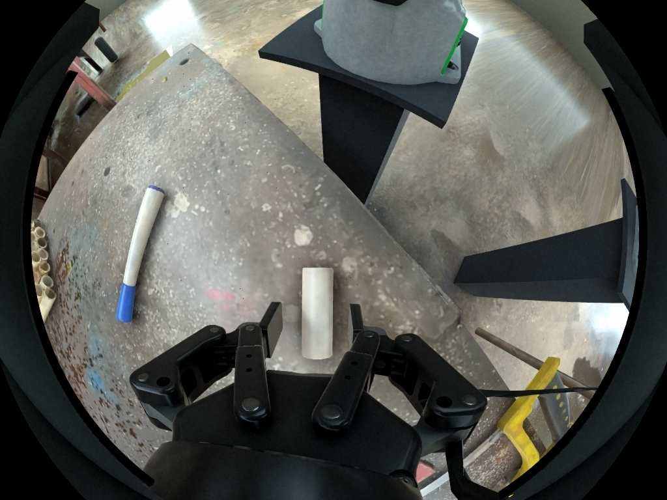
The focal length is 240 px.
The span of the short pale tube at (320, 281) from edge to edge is 2.1 cm.
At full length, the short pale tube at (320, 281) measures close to 6.4 cm.
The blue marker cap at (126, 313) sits 16.4 cm from the camera.
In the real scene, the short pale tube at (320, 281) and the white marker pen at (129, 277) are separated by 17.9 cm, point to point.
